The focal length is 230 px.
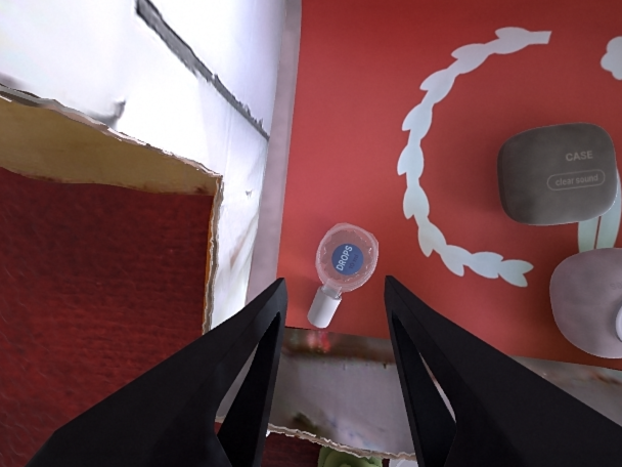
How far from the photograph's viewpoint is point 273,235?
145 millimetres

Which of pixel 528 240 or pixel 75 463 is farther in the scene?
pixel 528 240

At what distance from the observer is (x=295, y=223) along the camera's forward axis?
14.1cm

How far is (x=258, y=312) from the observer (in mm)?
79

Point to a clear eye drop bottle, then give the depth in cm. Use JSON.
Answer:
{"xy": [358, 253], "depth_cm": 12.2}

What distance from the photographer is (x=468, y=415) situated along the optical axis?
0.04 m

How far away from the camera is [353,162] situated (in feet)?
0.43

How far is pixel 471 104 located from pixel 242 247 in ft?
0.49

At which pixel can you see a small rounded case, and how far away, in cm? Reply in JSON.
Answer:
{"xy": [553, 173], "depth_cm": 9.6}

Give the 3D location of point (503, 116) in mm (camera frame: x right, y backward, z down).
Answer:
(112, -117, -68)

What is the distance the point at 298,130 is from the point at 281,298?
0.305 ft

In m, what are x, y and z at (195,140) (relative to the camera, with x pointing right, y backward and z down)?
(-0.034, -0.072, -0.029)

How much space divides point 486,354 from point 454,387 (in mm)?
11

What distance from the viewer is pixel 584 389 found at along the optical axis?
12.2cm

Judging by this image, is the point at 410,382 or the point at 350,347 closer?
the point at 410,382

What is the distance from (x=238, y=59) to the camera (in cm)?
8.7

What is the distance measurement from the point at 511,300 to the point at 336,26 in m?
0.19

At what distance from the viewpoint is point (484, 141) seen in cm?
12.0
